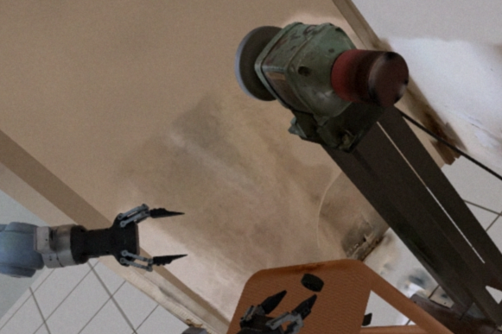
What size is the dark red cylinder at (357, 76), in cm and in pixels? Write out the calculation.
Real span ≈ 11.6 cm
Edges: (330, 75), (408, 80)
Apparent span = √((408 − 330)² + (80 − 75)²) = 78 px
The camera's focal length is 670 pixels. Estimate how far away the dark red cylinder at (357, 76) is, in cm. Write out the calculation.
Depth = focal length × real span / apparent span = 670 × 11.6 / 78 = 99.6 cm
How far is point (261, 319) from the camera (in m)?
1.150
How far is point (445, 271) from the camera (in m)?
1.490
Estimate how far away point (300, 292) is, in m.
1.257
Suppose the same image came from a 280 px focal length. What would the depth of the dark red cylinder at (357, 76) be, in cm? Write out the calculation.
Depth = focal length × real span / apparent span = 280 × 11.6 / 78 = 41.6 cm
